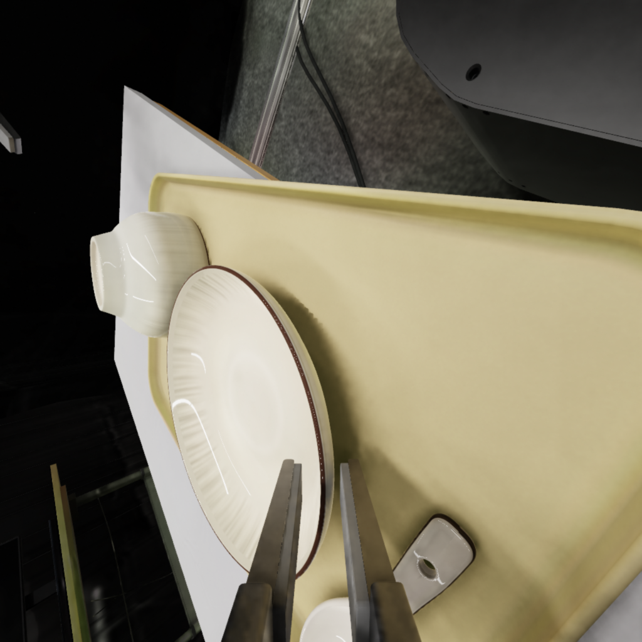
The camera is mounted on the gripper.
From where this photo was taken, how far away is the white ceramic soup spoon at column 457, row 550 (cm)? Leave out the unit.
9.4

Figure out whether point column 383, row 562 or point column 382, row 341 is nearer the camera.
point column 383, row 562

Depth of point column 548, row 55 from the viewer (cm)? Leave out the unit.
20.8

